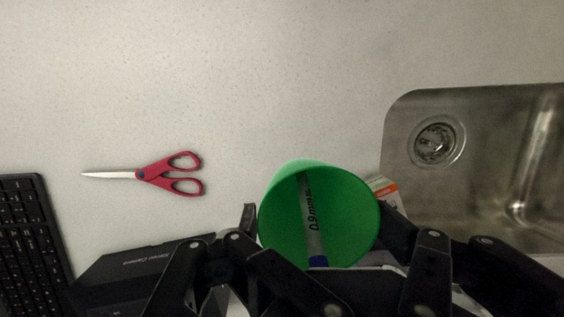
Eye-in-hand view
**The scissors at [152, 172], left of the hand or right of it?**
left

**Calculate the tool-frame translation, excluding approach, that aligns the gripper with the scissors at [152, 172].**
left by 196 millimetres, down by 22 millimetres

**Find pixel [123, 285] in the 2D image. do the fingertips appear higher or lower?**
higher

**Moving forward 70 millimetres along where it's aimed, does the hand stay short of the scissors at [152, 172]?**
yes

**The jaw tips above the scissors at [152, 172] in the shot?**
no

